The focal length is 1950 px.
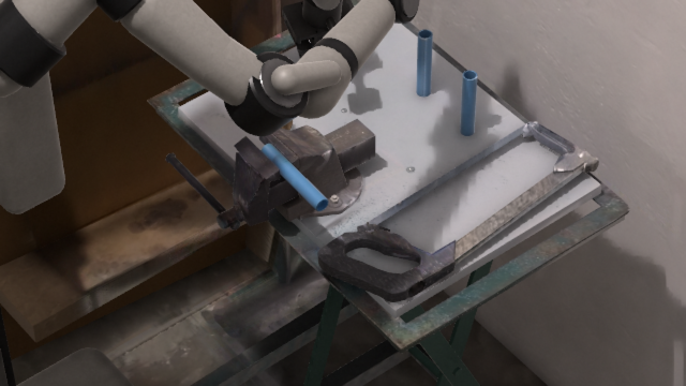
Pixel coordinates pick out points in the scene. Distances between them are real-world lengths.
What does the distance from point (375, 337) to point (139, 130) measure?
1.960ft

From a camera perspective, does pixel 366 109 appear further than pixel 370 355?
No

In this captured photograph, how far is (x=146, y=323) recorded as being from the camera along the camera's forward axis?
142.72 inches

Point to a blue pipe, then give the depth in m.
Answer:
[311,198], 2.604 m

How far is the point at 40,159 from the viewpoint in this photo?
2531mm

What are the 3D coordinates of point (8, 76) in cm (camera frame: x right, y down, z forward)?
(-39.2, -13.6, 227.5)

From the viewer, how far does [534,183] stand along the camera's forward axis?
2.79 metres

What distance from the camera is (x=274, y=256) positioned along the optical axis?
3.68 metres

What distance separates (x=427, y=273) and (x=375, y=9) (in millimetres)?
382

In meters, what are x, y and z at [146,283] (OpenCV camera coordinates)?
(-0.369, 0.170, 3.649)

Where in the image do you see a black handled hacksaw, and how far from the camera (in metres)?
[419,282], 2.643 metres

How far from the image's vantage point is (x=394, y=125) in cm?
287.7

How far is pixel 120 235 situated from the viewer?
11.294 feet

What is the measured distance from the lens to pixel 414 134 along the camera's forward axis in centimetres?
286.4

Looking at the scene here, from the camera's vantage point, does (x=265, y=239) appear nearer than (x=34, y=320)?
No

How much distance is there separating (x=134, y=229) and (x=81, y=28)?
1.460 feet

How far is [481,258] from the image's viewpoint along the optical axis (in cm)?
269.0

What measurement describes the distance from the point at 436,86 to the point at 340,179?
10.77 inches

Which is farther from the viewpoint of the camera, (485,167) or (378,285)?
(485,167)
